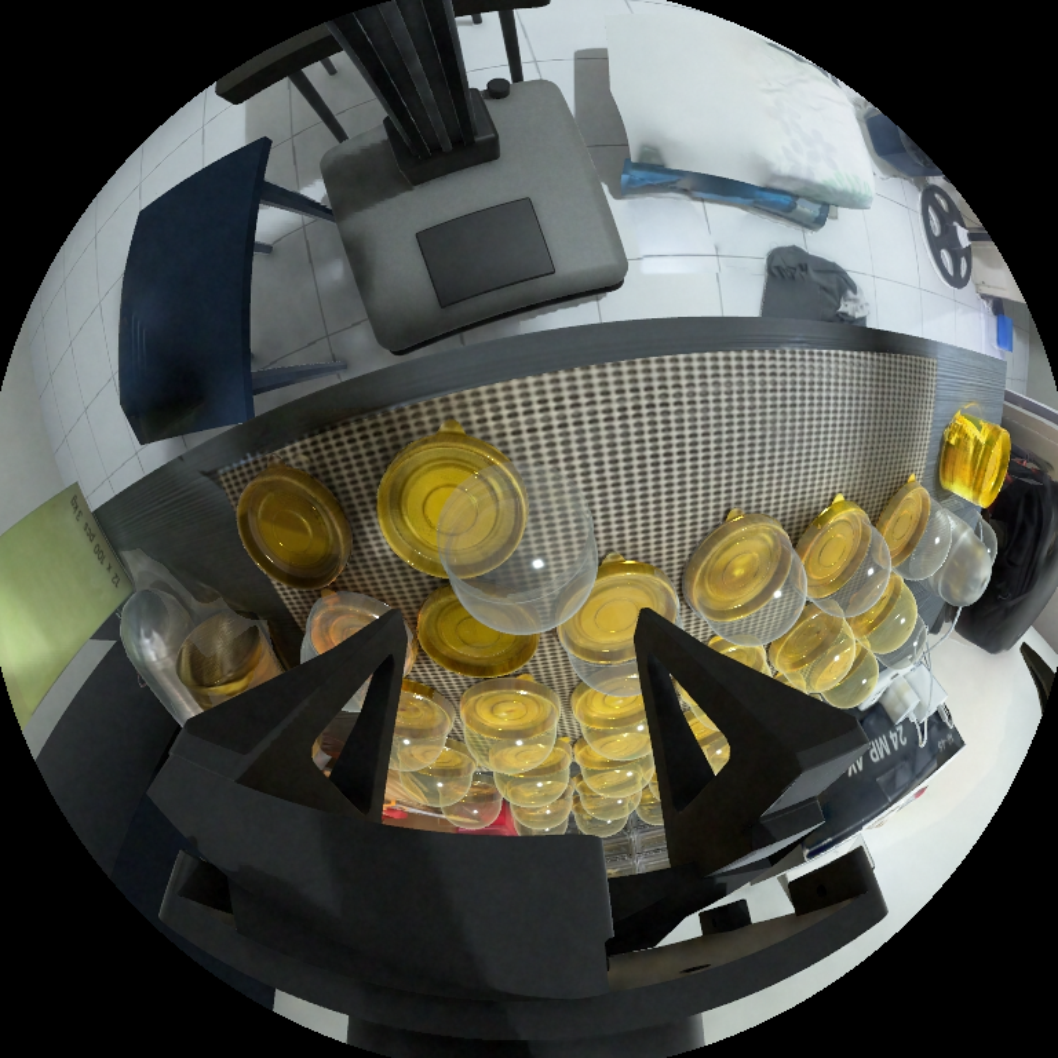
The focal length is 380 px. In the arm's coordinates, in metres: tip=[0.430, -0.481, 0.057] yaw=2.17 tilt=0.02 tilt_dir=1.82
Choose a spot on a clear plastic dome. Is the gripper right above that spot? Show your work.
Clear plastic dome: pixel (518, 540)
Where the gripper would land: (519, 602)
Error right in the picture ≈ 0.000 m
Error up in the picture ≈ 0.019 m
Picture right, in the arm's axes = (cos(yaw), sin(yaw)) = (cos(2.17), sin(2.17)) = (-0.564, 0.826)
Picture up, in the arm's axes = (-sin(yaw), cos(yaw)) = (-0.826, -0.564)
Move = error right × picture right + error up × picture up = 0.000 × (-0.564, 0.826) + 0.019 × (-0.826, -0.564) = (-0.016, -0.011) m
New position = tip + move = (0.430, -0.481) + (-0.016, -0.011) = (0.414, -0.492) m
Length of the move = √((-0.016)² + (-0.011)²) = 0.019 m
Lined up (within 0.02 m)? 0.019 < 0.02, so yes
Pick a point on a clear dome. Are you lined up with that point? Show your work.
Clear dome: pixel (504, 717)
Where the gripper would land: (519, 602)
Error right in the picture ≈ -0.008 m
Error up in the picture ≈ -0.112 m
Picture right, in the arm's axes = (cos(yaw), sin(yaw)) = (cos(2.17), sin(2.17)) = (-0.564, 0.826)
Picture up, in the arm's axes = (-sin(yaw), cos(yaw)) = (-0.826, -0.564)
Move = error right × picture right + error up × picture up = -0.008 × (-0.564, 0.826) + (-0.112) × (-0.826, -0.564) = (0.097, 0.057) m
New position = tip + move = (0.430, -0.481) + (0.097, 0.057) = (0.527, -0.424) m
Length of the move = √(0.097² + 0.057²) = 0.113 m
Lined up (within 0.02 m)? 0.113 ≥ 0.02, so no
